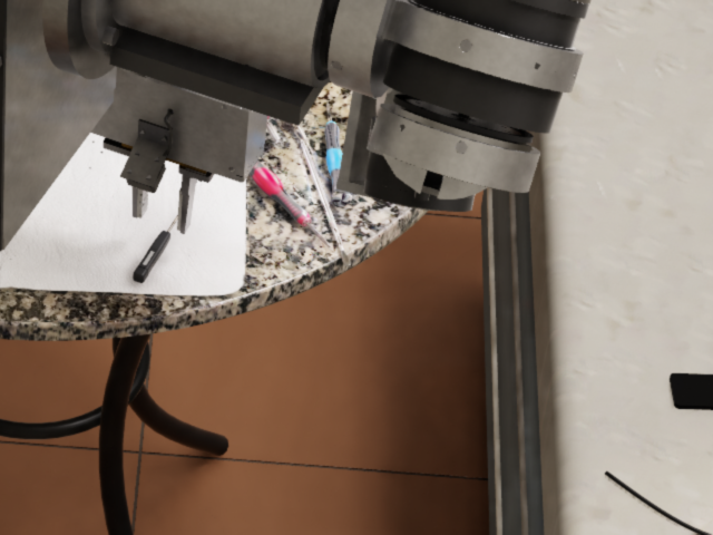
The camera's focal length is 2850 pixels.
* **distance camera to the black screwdriver at 147,262 (cm):** 223
* **point 528,7 depth (cm):** 153
* **estimated 3D distance, the black screwdriver at 147,262 to point 344,330 (cm):** 107
* **larger camera distance point 519,441 or point 342,303:** point 342,303
* **point 433,385 depth from viewpoint (cm):** 324
